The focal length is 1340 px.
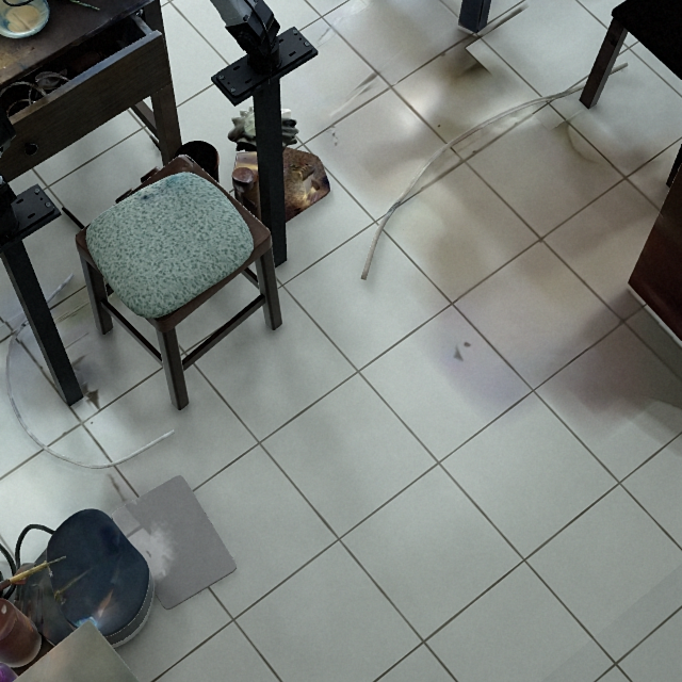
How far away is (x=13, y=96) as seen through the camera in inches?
111.46

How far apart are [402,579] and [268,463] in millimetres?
422

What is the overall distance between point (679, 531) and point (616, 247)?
76.5 centimetres

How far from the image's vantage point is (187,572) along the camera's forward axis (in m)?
3.061

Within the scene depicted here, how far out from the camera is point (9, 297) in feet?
11.039

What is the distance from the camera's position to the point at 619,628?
3.033 meters

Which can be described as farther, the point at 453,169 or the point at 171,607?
the point at 453,169

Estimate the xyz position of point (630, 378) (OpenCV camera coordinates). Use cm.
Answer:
(71.4, 9.3, 330.1)

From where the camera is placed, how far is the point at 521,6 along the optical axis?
3.795 metres

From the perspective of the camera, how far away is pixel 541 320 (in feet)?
11.045

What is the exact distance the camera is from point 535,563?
3095 millimetres

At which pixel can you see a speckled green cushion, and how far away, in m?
(146, 240), 2.871 m

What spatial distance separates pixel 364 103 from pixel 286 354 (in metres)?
0.780

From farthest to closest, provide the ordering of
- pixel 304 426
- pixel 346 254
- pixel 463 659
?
pixel 346 254
pixel 304 426
pixel 463 659

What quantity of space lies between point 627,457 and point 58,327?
4.693 feet

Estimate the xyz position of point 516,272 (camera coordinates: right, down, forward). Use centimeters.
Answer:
(44.9, -17.6, 342.5)

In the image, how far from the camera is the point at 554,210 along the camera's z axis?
3.506m

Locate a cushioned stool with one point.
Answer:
(183, 163)

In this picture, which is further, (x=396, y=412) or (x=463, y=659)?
(x=396, y=412)
